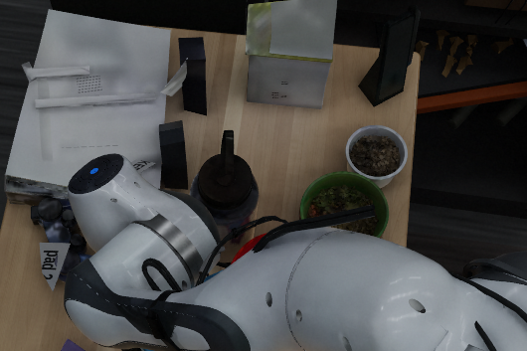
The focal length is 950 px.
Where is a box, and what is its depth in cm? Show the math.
Pixel: (293, 74)
Edge pixels: (285, 106), (292, 0)
Size in the image = sqrt((292 - 285)**2 + (106 - 0)**2) = 106 px
Real size ~ 16.6 cm
Distance from the camera = focal length * real size / size in the image = 950 * 16.6 / 106 = 148.8 cm
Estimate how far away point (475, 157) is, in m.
2.462
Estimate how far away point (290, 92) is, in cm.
143.3
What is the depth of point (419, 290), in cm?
69.7
